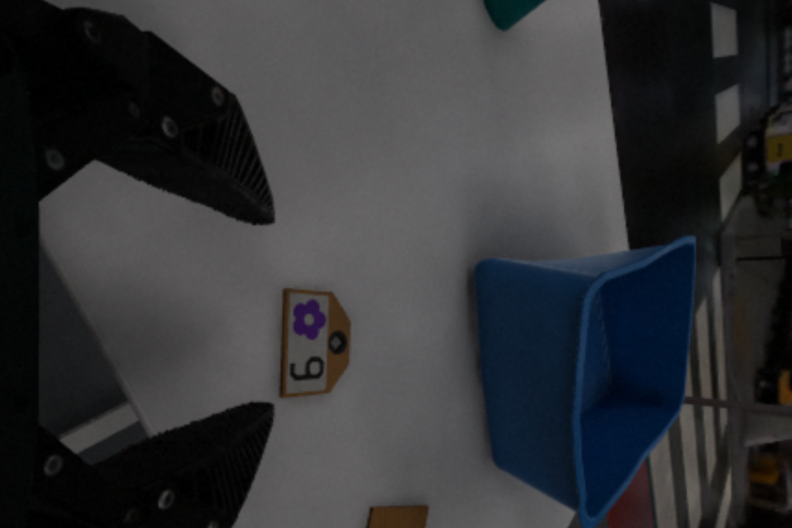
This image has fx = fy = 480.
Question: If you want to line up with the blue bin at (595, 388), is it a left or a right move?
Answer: right

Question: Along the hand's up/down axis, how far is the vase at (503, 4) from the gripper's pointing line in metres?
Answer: 0.236 meters up

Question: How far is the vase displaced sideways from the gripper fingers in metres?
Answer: 0.092 meters right

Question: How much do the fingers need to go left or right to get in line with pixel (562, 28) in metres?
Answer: 0.149 meters right

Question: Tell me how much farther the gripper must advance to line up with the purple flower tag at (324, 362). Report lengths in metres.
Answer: ~0.054 meters

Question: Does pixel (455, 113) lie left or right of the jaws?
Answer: right

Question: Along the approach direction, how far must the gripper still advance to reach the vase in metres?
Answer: ~0.183 meters

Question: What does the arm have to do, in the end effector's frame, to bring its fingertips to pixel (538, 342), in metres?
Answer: 0.115 meters right / 0.018 meters down / 0.128 meters forward

